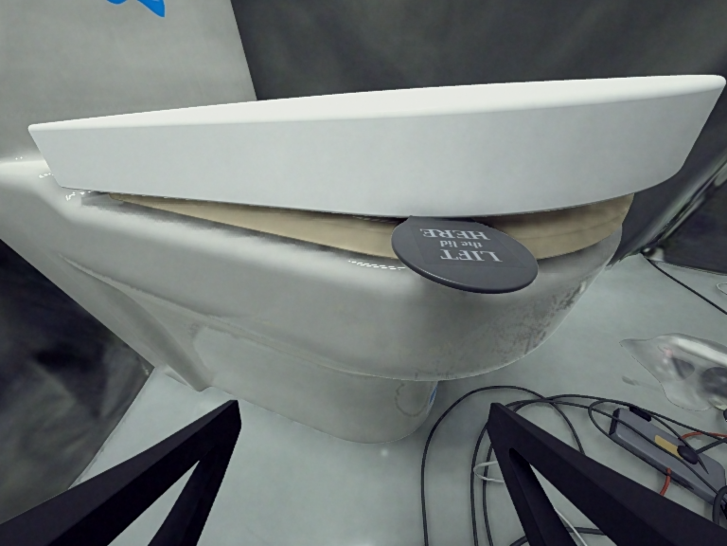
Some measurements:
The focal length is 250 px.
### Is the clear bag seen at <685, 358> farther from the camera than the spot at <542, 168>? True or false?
true

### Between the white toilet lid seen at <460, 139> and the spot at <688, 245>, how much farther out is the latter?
about 28 in

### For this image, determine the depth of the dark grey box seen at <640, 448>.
about 14 in

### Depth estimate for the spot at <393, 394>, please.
about 12 in

